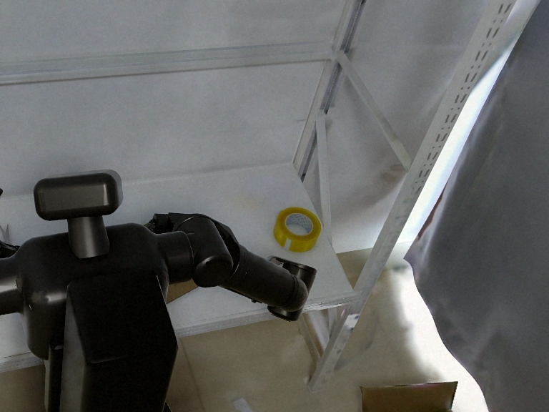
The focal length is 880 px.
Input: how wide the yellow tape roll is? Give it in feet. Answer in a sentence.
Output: It's about 0.4 feet across.
